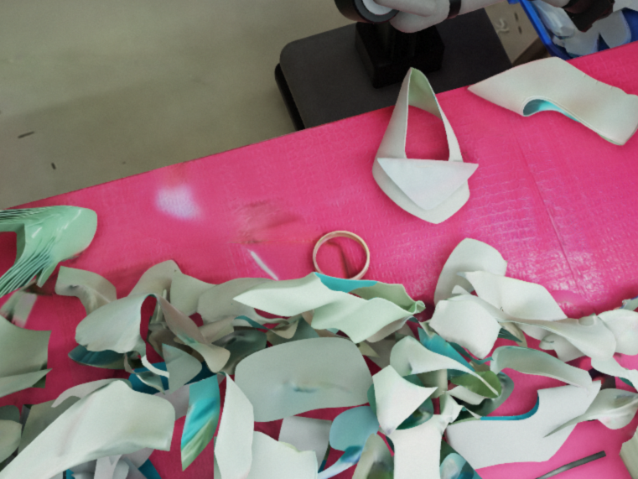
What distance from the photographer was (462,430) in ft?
5.66

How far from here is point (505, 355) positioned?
1.70 meters

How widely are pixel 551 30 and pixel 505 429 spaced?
0.92m

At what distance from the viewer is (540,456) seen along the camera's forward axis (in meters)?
1.71

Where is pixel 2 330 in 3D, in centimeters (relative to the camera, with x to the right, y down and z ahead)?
(-45.1, 12.9, 177.0)

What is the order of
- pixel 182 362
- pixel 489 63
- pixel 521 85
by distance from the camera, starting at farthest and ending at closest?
pixel 489 63 > pixel 521 85 > pixel 182 362

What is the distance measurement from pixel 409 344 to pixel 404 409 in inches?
4.18

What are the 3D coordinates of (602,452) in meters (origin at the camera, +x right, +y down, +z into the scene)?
(0.398, 0.299, 1.753)

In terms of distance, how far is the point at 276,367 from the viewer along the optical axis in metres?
1.66

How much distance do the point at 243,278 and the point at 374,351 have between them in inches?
8.44

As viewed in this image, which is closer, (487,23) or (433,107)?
(433,107)

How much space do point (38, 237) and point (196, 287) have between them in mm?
248

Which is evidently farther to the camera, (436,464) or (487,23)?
(487,23)

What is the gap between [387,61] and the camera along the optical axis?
2620 mm

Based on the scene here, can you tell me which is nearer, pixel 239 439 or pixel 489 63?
pixel 239 439

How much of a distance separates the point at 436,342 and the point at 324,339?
152 millimetres

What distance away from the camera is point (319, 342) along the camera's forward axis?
1694 millimetres

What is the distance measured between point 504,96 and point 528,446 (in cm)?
57.2

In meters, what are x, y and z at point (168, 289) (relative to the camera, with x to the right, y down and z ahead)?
(-0.220, 0.074, 1.823)

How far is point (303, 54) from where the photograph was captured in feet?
8.95

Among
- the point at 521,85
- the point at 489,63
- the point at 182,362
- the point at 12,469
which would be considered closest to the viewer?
the point at 12,469

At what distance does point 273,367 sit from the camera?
166.4cm

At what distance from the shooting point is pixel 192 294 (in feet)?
5.83
